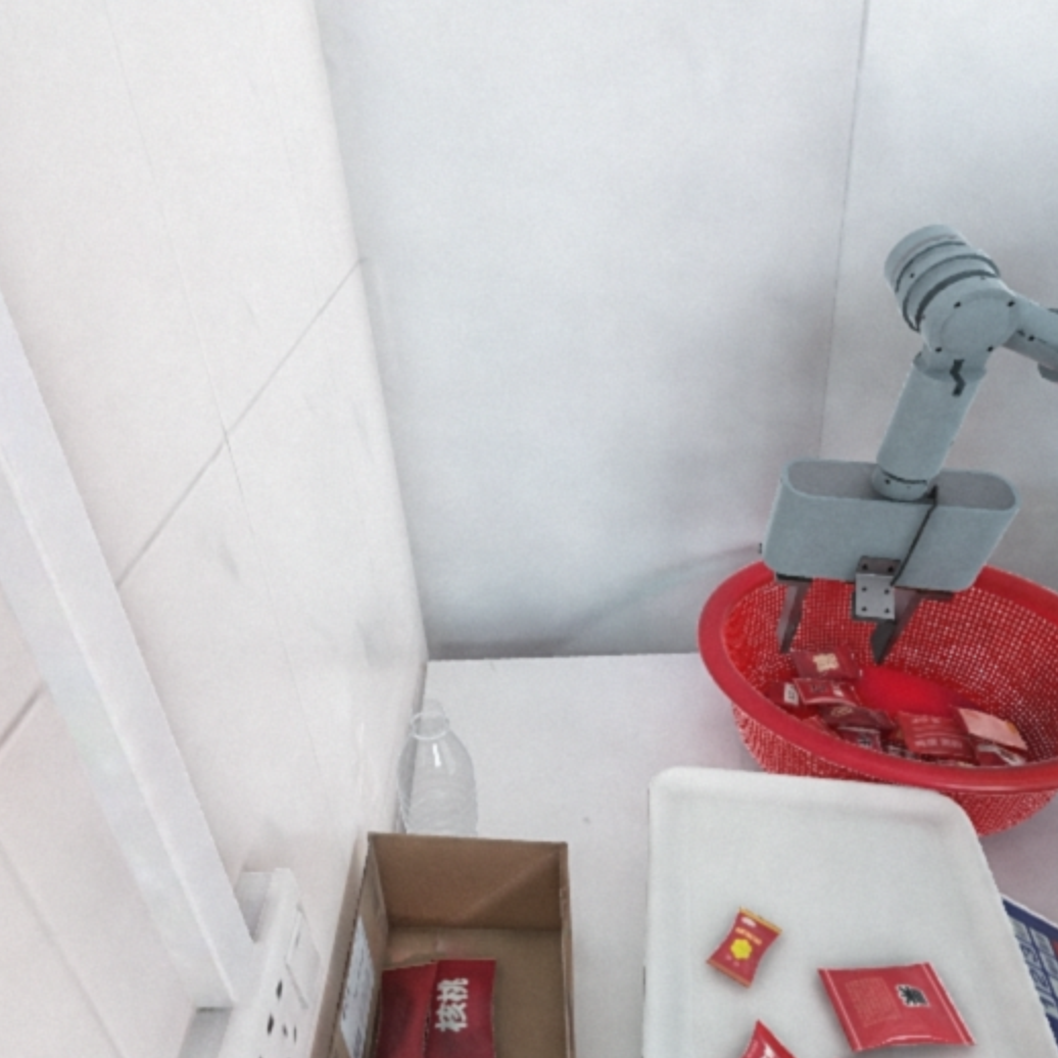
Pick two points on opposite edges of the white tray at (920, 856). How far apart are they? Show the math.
Physical size ~ 22.2 cm
Opposite edges: (645, 960), (1024, 960)
Size in pixels = 1024 - 645 = 379 px
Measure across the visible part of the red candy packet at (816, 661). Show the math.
Physical size ~ 6.4 cm
Opposite edges: (792, 661), (855, 661)
Size in pixels = 855 - 792 = 63 px
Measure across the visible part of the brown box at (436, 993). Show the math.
Physical size ~ 15.0 cm
Opposite edges: (339, 993), (573, 993)
Size in pixels = 573 - 339 = 234 px
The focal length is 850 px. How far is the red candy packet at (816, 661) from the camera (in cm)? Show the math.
Distance from the camera = focal length * physical size / size in pixels = 850 * 6.4 / 63 = 86.3 cm
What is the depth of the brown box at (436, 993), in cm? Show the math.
Distance from the camera = focal length * physical size / size in pixels = 850 * 15.0 / 234 = 54.5 cm
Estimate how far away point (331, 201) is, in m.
0.74
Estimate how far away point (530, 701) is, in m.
0.93
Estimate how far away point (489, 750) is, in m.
0.87
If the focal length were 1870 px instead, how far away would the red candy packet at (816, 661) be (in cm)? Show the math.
Distance from the camera = focal length * physical size / size in pixels = 1870 * 6.4 / 63 = 190.0 cm
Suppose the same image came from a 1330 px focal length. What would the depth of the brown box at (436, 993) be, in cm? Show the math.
Distance from the camera = focal length * physical size / size in pixels = 1330 * 15.0 / 234 = 85.3 cm
